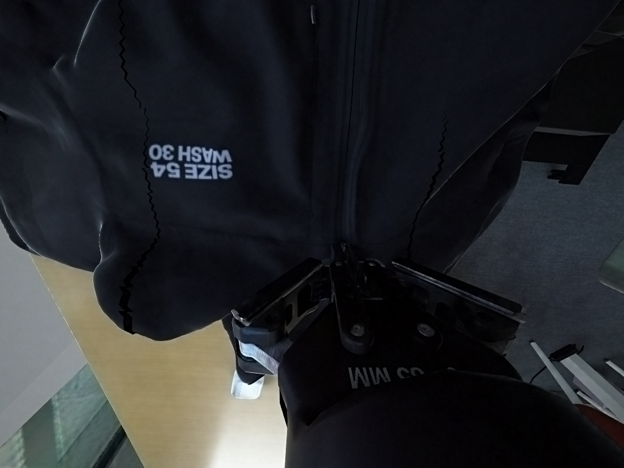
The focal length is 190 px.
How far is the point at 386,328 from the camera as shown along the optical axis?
8.0 centimetres

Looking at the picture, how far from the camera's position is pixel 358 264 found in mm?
135

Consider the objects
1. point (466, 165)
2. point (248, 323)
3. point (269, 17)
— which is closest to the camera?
point (248, 323)

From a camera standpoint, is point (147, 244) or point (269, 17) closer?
point (269, 17)

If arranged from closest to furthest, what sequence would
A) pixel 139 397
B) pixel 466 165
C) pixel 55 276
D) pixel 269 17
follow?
pixel 269 17, pixel 466 165, pixel 55 276, pixel 139 397

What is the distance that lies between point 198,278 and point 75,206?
0.115m

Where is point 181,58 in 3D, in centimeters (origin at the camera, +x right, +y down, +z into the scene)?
(-7.4, -10.0, 10.9)

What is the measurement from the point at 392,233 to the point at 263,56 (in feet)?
0.479

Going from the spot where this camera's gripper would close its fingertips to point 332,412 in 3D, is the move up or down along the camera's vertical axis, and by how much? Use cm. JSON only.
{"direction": "down", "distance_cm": 2.2}

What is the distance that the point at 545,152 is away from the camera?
2.415 ft

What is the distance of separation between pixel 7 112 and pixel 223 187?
0.169 meters

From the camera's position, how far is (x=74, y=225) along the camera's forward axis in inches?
6.35

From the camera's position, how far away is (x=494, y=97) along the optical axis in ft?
0.420

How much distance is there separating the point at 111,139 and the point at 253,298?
150 millimetres

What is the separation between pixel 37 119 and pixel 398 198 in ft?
0.869

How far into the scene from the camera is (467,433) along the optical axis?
30 mm

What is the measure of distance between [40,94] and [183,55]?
0.103m

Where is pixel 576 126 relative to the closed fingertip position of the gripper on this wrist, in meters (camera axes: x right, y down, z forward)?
(0.826, -0.364, 0.450)

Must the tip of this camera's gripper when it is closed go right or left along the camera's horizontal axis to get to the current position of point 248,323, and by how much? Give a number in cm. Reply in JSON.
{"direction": "left", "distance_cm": 5.3}

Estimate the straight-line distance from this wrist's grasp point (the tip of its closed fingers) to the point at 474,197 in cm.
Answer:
13.5

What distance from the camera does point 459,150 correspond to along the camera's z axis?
0.135 m

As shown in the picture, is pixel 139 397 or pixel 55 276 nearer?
pixel 55 276

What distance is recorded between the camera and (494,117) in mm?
130

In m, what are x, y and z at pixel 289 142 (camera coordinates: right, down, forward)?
(-0.016, -0.063, 0.132)

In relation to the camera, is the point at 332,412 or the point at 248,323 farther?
the point at 248,323

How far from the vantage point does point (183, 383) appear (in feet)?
0.986

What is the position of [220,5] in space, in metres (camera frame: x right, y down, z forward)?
(-0.051, -0.127, 0.108)
